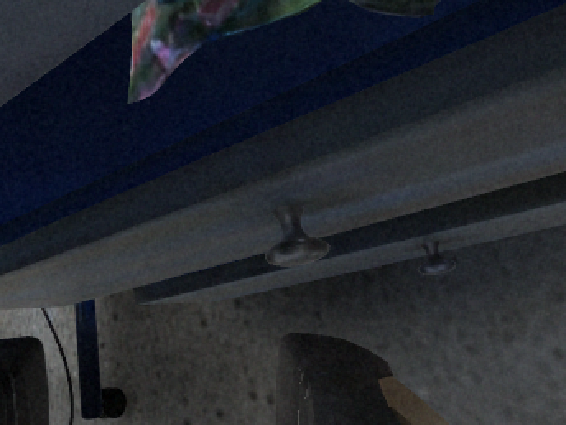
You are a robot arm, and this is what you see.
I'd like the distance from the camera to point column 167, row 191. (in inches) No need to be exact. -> roughly 9 inches
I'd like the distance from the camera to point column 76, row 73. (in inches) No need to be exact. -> roughly 17 inches
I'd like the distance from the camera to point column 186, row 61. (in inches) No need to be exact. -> roughly 14 inches
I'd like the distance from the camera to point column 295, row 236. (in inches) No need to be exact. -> roughly 9 inches
